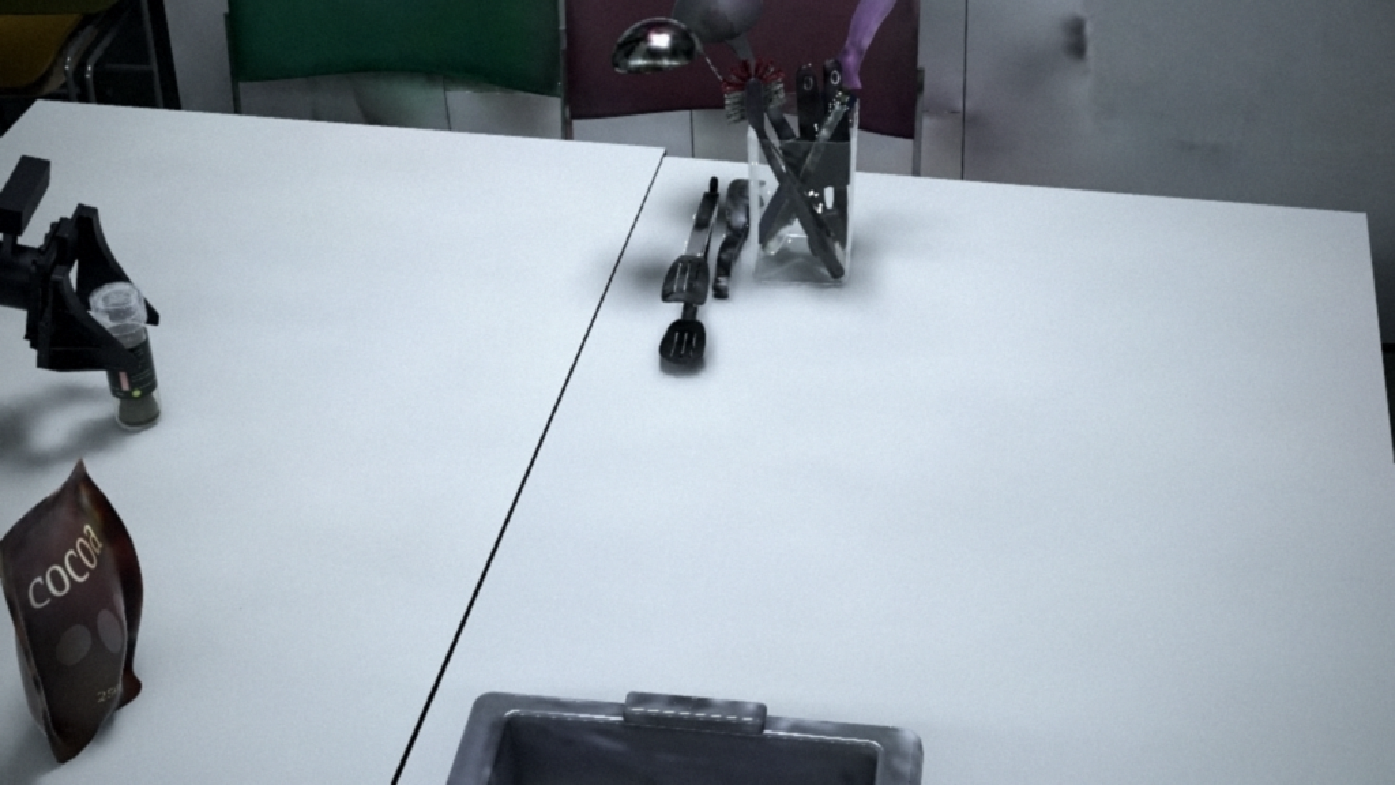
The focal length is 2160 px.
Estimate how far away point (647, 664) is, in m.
1.70
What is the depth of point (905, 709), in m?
1.66
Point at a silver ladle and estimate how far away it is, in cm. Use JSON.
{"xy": [643, 41], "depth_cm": 202.4}
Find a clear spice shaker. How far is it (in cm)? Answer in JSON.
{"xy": [134, 406], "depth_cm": 196.1}
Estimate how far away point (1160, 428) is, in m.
1.95
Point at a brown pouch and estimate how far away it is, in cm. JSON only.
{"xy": [76, 622], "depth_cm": 160.2}
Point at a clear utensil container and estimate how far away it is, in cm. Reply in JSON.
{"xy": [792, 216], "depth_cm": 211.8}
